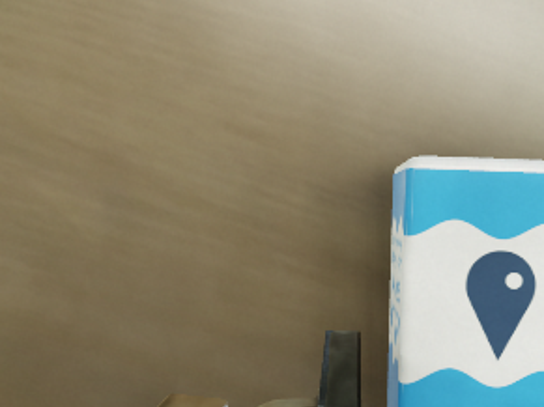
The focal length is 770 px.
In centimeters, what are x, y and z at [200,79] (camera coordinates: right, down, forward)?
(-1.7, -3.1, 19.6)

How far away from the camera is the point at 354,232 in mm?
193

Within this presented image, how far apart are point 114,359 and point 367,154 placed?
0.273ft

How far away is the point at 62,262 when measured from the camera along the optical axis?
0.200 metres

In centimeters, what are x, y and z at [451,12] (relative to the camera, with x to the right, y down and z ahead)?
(4.5, -4.7, 19.0)

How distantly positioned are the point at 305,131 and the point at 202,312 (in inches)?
2.08

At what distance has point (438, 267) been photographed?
5.97 inches

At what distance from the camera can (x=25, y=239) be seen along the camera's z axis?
0.659ft

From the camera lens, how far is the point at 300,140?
19.4 centimetres

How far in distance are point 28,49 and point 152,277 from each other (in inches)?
2.55

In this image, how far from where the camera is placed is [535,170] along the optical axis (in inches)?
5.90

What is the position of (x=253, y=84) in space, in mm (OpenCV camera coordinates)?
(-4, -29, 195)

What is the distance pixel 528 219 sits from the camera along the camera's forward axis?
0.492 feet

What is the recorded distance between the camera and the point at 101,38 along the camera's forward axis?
0.199 m

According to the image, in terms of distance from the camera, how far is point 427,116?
0.191 meters
